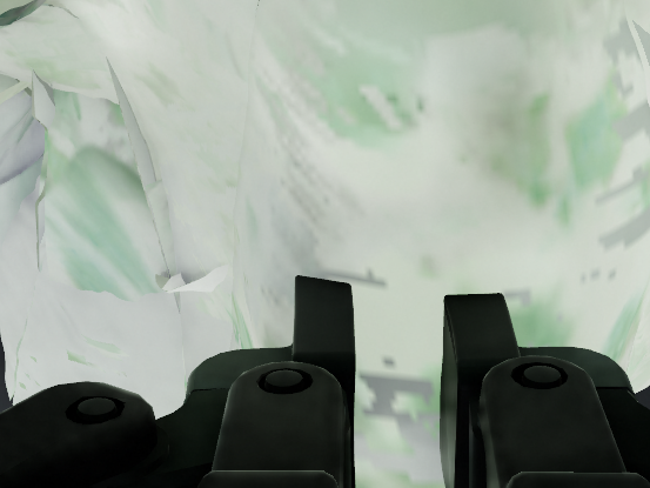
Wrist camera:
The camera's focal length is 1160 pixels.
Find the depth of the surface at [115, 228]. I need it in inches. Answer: 7.6 inches
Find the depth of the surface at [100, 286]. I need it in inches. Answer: 7.9 inches
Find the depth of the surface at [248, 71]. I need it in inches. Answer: 5.8 inches
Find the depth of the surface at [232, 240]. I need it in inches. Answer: 6.7 inches
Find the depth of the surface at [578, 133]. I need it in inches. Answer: 5.5 inches
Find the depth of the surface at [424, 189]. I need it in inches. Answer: 5.5 inches
